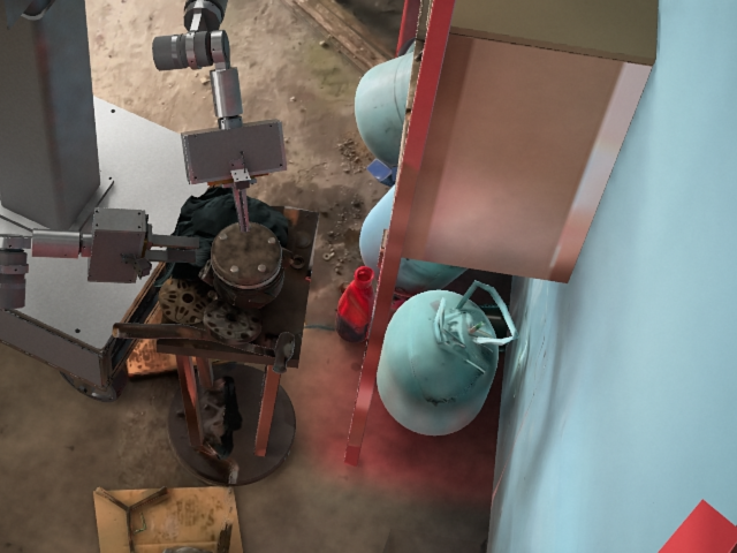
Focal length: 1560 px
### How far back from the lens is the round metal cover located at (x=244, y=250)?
8.8 feet

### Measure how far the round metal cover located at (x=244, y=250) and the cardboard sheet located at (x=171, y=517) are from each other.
2.5 feet

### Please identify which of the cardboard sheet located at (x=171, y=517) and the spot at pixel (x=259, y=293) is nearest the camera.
the spot at pixel (x=259, y=293)

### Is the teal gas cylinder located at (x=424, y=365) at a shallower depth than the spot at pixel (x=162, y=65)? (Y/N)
N

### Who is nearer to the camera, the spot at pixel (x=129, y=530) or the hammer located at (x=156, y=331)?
the hammer located at (x=156, y=331)

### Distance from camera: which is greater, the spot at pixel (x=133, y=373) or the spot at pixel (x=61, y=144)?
the spot at pixel (x=133, y=373)

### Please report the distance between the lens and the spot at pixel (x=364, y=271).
10.9 feet

